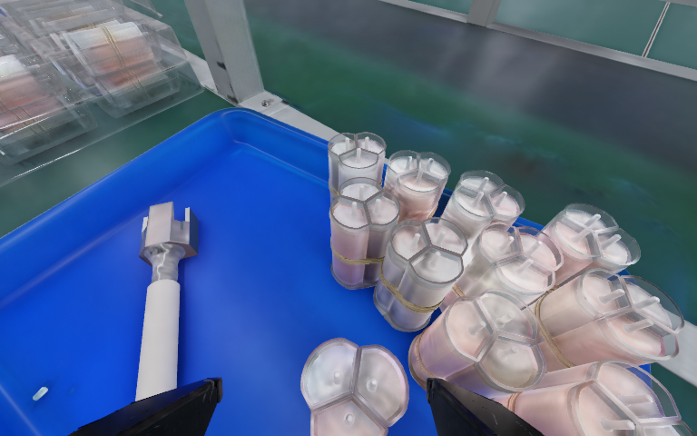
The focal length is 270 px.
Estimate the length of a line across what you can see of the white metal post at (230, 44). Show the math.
Real span: about 5.5 cm
Endpoints: (204, 54), (252, 36)
Span in the image = sqrt((252 - 204)^2 + (54 - 36)^2) = 51 px
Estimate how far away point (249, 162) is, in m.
0.242
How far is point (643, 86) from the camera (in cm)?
35.3
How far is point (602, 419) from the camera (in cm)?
8.4
